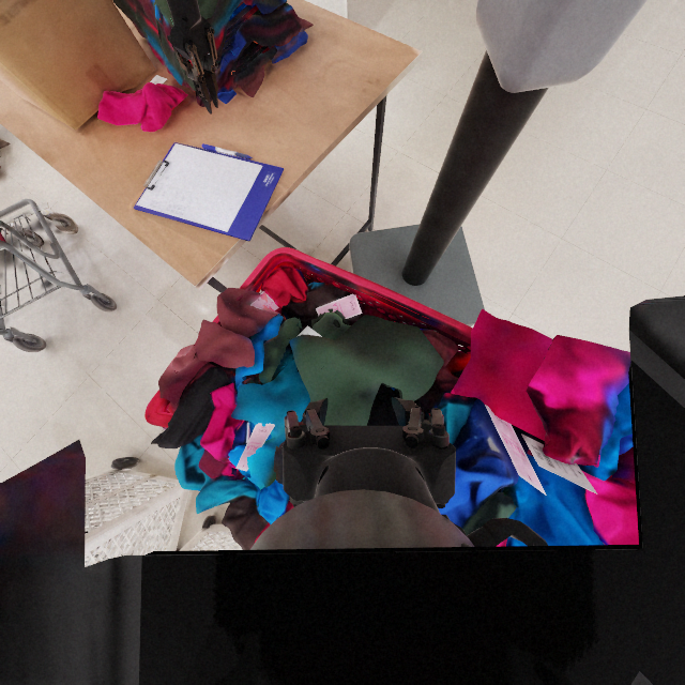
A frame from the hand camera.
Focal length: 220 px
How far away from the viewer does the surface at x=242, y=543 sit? Around 0.336 meters
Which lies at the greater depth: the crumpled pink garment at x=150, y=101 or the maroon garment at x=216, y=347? The crumpled pink garment
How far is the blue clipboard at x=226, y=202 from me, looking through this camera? Around 0.580 meters
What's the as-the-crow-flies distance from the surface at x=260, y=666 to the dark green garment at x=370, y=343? Around 0.337 meters
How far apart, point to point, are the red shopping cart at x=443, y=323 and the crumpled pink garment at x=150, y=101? Around 0.975 meters
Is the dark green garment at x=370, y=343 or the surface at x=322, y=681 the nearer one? The surface at x=322, y=681
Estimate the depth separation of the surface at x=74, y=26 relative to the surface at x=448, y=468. Around 0.453 meters
